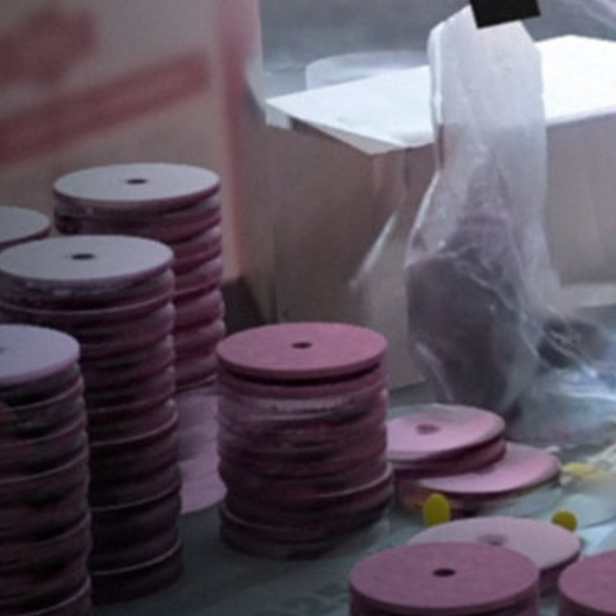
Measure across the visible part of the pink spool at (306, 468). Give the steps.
Physical size ≈ 8.6 cm
Edges: (218, 471), (387, 466)
Apparent size = √((387 - 218)² + (471 - 466)²) = 169 px
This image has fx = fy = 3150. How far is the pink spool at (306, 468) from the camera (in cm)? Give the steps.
Distance from the camera = focal length × physical size / apparent size = 3150 × 8.6 / 169 = 160.3 cm
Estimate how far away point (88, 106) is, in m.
1.877
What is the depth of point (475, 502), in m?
1.674
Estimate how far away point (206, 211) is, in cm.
166.2
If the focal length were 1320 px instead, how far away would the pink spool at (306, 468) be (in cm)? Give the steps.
Distance from the camera = focal length × physical size / apparent size = 1320 × 8.6 / 169 = 67.2 cm
